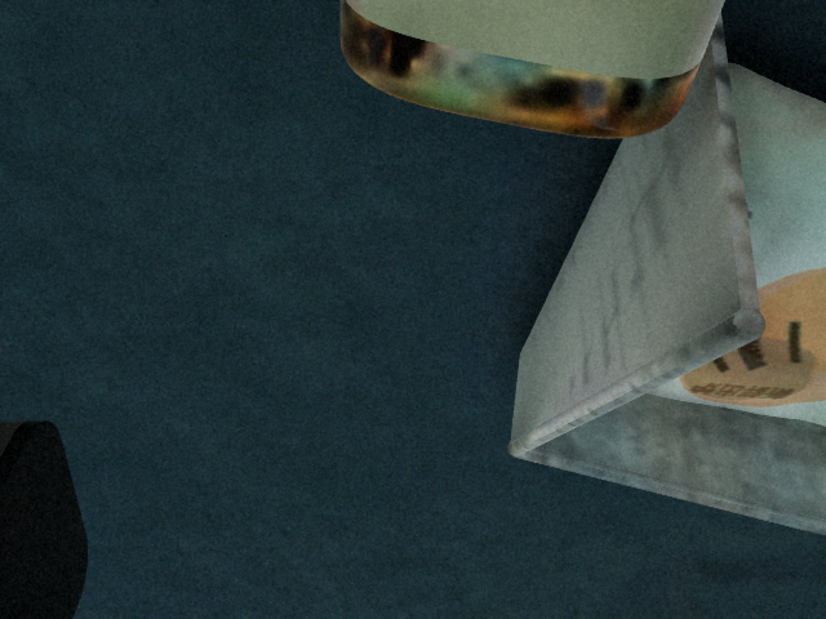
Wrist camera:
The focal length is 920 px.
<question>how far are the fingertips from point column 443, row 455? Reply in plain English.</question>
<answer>0.232 m in a straight line.</answer>
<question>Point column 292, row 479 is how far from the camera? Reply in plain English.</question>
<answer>I'd estimate 0.352 m.</answer>
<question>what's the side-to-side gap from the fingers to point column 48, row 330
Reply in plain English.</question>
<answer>Maybe 0.131 m to the left.</answer>
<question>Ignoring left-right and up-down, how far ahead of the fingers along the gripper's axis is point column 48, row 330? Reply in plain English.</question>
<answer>Point column 48, row 330: 0.186 m.</answer>
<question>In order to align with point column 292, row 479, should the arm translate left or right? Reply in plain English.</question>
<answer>left</answer>
